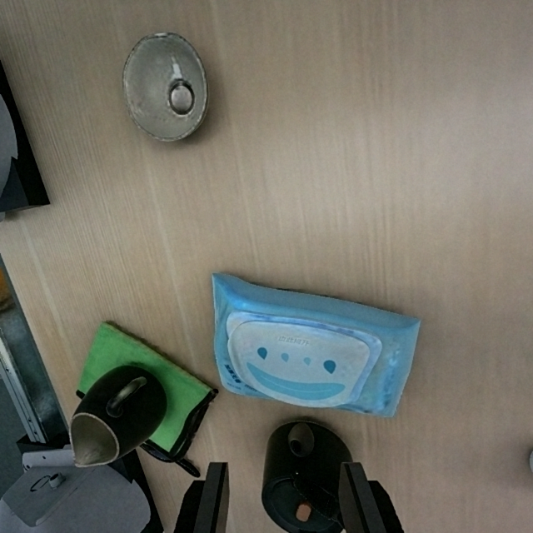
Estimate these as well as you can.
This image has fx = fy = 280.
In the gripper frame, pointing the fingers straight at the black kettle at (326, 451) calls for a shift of 5.0 centimeters right and 13.3 centimeters down.
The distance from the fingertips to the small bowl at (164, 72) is 28.8 centimeters.
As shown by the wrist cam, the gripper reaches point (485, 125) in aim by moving up.
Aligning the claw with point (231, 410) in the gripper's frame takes 4.9 centimeters left and 14.2 centimeters down.
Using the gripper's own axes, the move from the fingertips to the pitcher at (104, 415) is 16.4 centimeters left, 10.2 centimeters down and 14.4 centimeters forward.
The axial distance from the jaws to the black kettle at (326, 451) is 13.2 centimeters.
